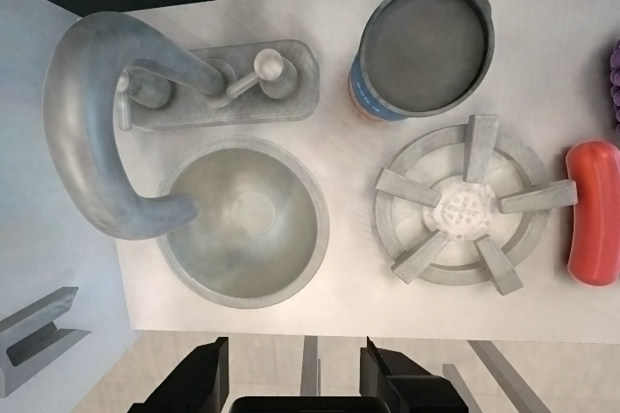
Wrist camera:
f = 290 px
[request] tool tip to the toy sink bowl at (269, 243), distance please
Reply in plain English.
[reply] The gap from the gripper tips to the toy sink bowl is around 20.2 cm.
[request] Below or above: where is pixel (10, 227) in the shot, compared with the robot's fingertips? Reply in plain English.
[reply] Pixel (10, 227) appears above the robot's fingertips in the shot.
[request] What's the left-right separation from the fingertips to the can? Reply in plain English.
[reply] Lining my fingers up with the can takes a sideways move of 6.3 cm right.
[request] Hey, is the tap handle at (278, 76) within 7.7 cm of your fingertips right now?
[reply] No.
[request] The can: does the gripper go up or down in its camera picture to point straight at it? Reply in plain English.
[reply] To face the can head-on, the arm should shift in its camera frame up.
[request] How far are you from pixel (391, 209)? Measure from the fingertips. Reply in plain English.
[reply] The gap between the jaw tips and pixel (391, 209) is about 15.2 cm.
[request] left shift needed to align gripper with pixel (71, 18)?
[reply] Yes.
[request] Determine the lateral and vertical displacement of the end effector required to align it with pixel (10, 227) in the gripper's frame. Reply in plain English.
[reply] In its own frame, the gripper should go toward pixel (10, 227) by 18.0 cm left and 4.0 cm up.
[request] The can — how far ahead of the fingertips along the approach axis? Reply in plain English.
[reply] Only counting the approach direction, the can is forward of the fingertip plane by 4.4 cm.
